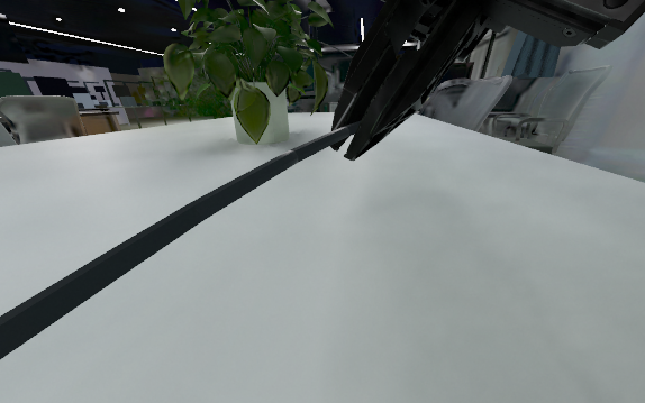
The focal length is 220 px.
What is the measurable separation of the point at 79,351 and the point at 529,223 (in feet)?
0.895

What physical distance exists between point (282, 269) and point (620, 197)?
319mm

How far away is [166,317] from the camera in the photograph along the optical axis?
10.0cm

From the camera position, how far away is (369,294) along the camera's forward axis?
111 mm

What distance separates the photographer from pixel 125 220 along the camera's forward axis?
186mm

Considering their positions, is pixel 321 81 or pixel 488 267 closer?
pixel 488 267

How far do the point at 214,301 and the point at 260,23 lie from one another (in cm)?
58.0

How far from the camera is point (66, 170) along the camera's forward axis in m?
0.337

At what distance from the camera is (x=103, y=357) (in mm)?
84

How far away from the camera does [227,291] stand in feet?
0.372

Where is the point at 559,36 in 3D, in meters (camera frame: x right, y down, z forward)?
(0.082, -0.057, 0.080)

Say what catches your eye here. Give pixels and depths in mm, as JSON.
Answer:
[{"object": "green potted plant", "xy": [270, 121], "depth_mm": 485}]

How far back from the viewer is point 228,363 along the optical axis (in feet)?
0.267

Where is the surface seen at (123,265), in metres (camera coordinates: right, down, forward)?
(-0.040, 0.013, 0.043)

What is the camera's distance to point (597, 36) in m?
0.072

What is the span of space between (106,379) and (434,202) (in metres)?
0.233

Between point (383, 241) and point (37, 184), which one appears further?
point (37, 184)

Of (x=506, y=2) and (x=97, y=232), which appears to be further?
(x=97, y=232)
